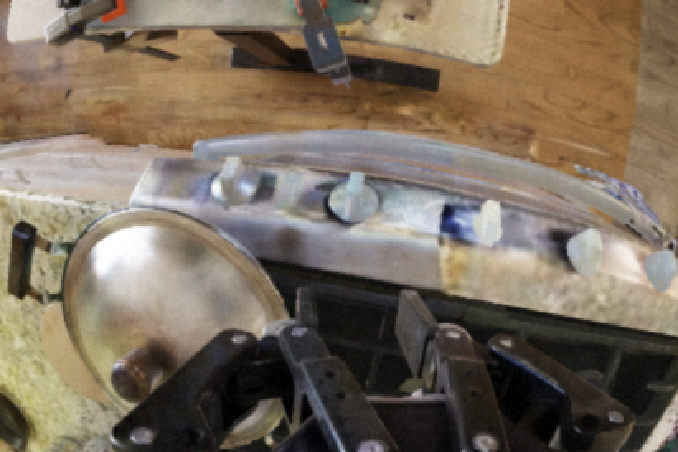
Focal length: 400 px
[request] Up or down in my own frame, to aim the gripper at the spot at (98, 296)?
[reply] Down.
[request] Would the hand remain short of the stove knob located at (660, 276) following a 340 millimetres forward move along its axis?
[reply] No.
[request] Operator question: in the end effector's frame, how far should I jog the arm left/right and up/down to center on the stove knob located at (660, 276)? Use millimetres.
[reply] Right 401 millimetres and down 47 millimetres.
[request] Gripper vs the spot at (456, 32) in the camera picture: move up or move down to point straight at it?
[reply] Up.
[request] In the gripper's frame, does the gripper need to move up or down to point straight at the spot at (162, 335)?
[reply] Down.
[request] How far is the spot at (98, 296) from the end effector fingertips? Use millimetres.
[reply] 264 millimetres.
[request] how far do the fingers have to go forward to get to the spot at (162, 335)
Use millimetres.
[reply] 122 millimetres.
